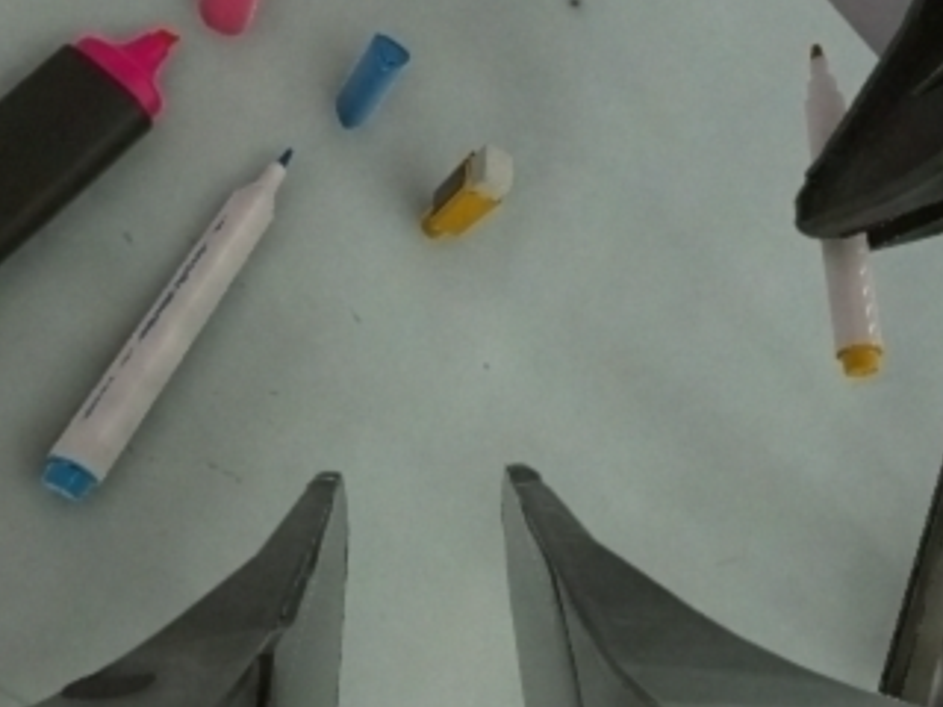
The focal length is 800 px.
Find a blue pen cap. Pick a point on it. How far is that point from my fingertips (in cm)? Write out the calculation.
Where the fingertips would meet: pixel (422, 453), depth ≈ 14.2 cm
Blue pen cap: pixel (384, 66), depth ≈ 22.1 cm
Ahead = object depth − fingertip depth = 22.1 − 14.2 = 7.9 cm
Right of the fingertips ≈ -1.0 cm
Down from the fingertips ≈ -10.1 cm
Distance = √(ahead² + right² + down²) = √(7.9² + (-1.0)² + (-10.1)²) = 12.9 cm
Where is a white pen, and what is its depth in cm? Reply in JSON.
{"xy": [75, 455], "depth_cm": 18.1}
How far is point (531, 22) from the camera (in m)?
0.291
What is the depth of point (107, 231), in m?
0.208
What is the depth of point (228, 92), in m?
0.232
